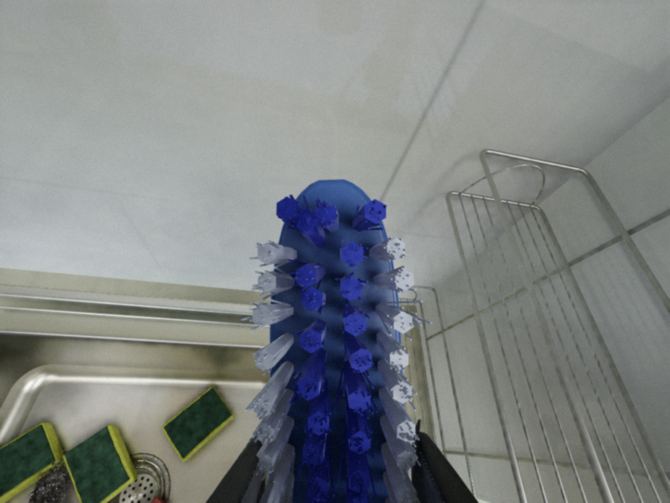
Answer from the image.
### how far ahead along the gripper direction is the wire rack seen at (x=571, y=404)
0.03 m

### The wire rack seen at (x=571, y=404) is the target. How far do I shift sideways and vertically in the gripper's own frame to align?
right by 0.10 m, down by 0.02 m

